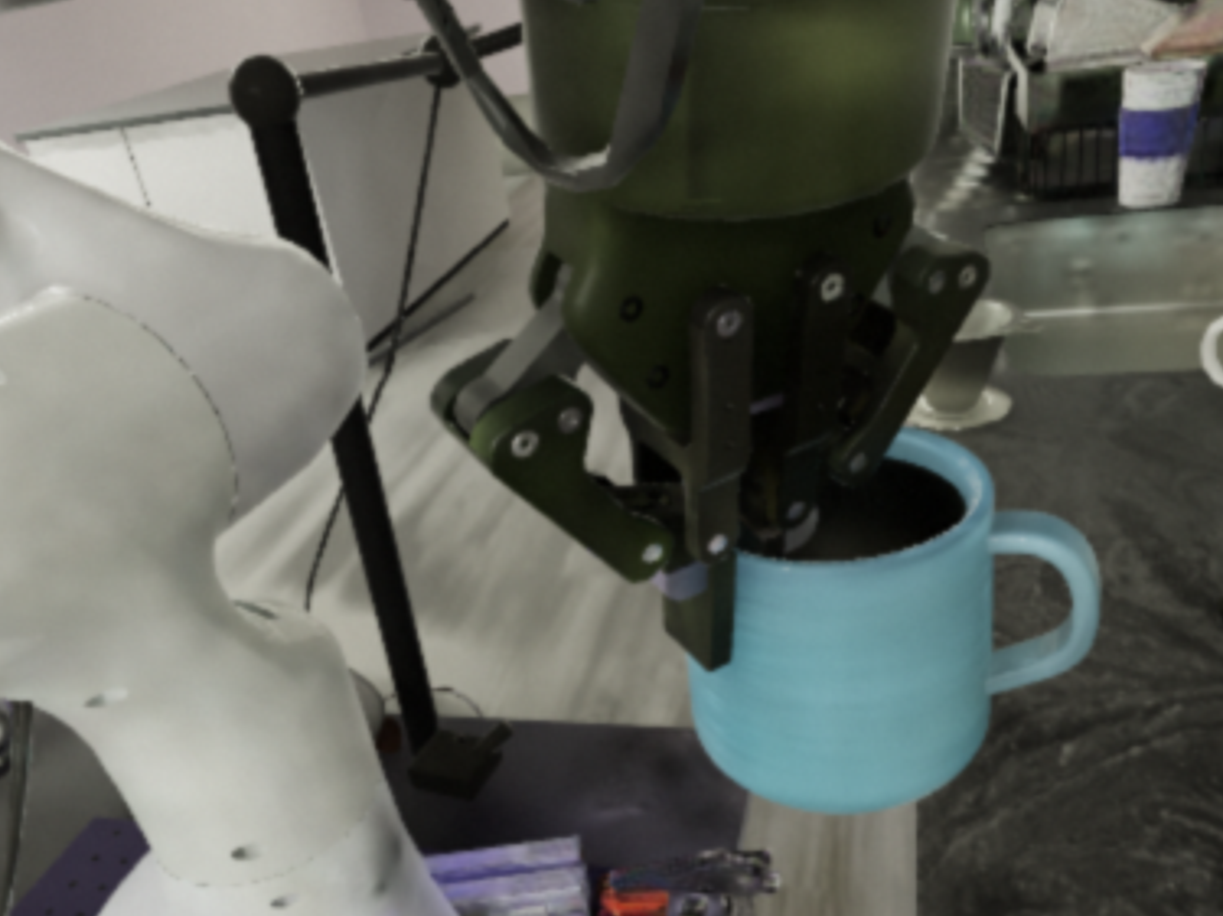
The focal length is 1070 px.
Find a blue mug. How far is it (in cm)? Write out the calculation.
Pixel: (843, 709)
Opposite edges: (727, 773), (1004, 512)
Size in the image = sqrt((1004 - 727)^2 + (773 - 512)^2) = 381 px
True size ≈ 10.1 cm
Distance from the camera = focal length * true size / size in the image = 1070 * 10.1 / 381 = 28.4 cm
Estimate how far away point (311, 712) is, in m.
0.453
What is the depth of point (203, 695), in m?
0.408
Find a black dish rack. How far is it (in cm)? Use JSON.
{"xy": [1064, 79], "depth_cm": 138.7}
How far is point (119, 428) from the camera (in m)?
0.354
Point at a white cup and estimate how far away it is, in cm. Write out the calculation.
Pixel: (1169, 132)
Opposite edges: (1146, 208), (1167, 62)
Size in the image = sqrt((1167 - 1146)^2 + (208 - 62)^2) = 148 px
True size ≈ 17.8 cm
Distance from the camera = focal length * true size / size in the image = 1070 * 17.8 / 148 = 128.7 cm
